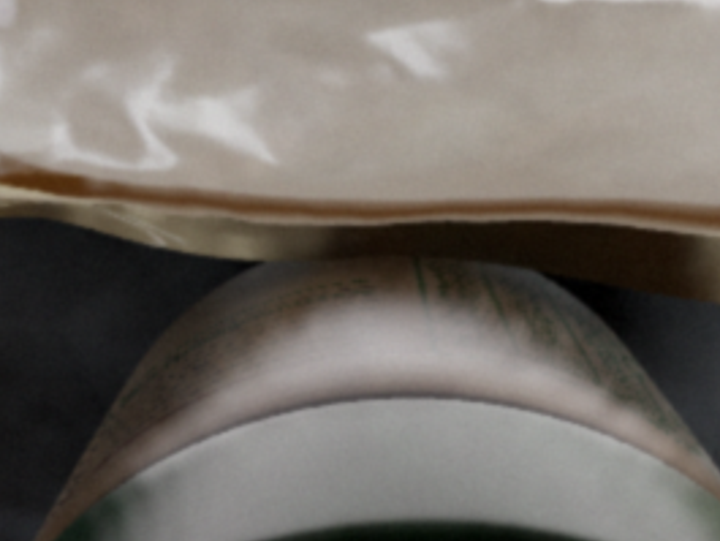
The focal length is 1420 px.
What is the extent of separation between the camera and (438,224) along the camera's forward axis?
131 millimetres

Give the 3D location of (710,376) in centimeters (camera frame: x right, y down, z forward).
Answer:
(4.0, 1.2, 16.0)

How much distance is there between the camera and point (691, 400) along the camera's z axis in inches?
6.31

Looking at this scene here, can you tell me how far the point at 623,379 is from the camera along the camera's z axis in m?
0.115

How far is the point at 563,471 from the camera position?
82 mm

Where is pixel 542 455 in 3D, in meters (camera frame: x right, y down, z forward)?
(0.011, 0.011, 0.084)

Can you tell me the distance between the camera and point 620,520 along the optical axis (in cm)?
7.7

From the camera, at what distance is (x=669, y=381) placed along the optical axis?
16.0cm

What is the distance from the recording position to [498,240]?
13.3 cm

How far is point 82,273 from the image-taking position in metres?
0.157

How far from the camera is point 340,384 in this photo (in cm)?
9.7
